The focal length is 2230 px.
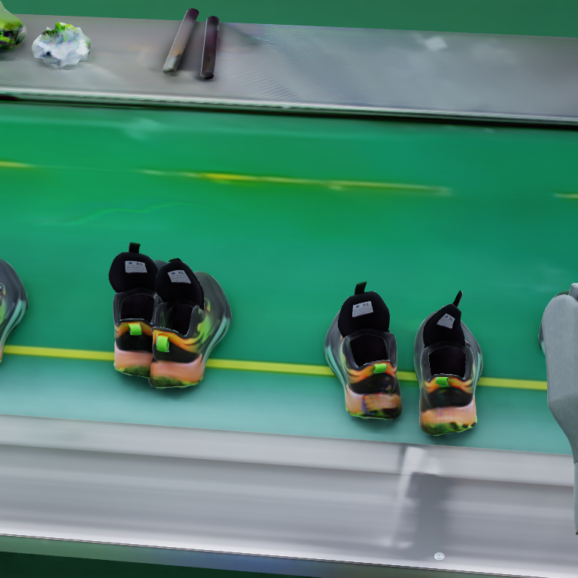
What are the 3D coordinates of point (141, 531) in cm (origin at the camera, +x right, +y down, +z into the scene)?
(-20.5, 33.7, 309.7)

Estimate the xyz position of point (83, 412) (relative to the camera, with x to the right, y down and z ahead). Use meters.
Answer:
(-0.305, 0.184, 3.318)

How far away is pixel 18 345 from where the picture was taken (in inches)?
135.42

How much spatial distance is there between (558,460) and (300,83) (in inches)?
40.17

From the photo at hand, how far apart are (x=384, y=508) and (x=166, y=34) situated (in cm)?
124.6

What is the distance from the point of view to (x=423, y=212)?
3.645m

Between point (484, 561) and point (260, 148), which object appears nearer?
point (484, 561)

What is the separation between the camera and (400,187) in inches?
145.57

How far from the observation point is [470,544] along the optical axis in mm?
3050

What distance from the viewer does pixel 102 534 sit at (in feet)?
10.159

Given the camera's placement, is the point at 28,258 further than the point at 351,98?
No

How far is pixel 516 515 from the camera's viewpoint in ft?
10.128

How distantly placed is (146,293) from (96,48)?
2.497 feet

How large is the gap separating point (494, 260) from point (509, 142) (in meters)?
0.313

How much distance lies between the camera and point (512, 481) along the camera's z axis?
313.6cm

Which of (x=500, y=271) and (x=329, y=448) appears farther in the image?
(x=500, y=271)

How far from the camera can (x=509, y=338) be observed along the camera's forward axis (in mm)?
3401
